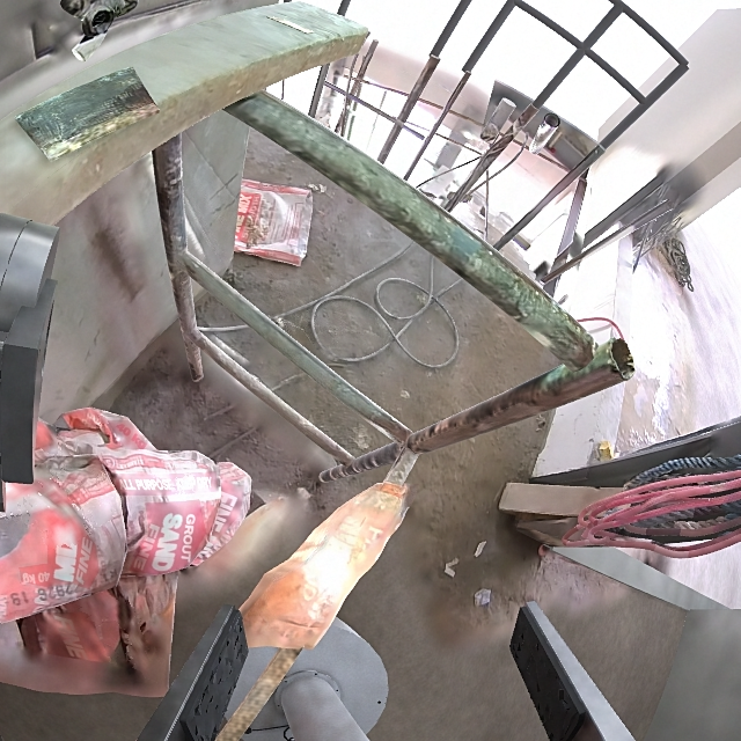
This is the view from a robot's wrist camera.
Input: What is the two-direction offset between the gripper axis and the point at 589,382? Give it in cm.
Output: 21 right, 6 up
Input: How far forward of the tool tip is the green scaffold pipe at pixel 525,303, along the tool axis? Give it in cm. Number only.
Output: 22
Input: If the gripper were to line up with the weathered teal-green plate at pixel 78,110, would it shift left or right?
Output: left
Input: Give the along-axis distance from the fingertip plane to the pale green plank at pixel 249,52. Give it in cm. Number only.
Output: 17
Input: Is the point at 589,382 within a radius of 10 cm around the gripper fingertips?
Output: Nope.
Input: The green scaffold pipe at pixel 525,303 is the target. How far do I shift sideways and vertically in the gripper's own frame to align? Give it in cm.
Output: 13 right, 14 up
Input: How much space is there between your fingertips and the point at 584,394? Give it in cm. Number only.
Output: 33
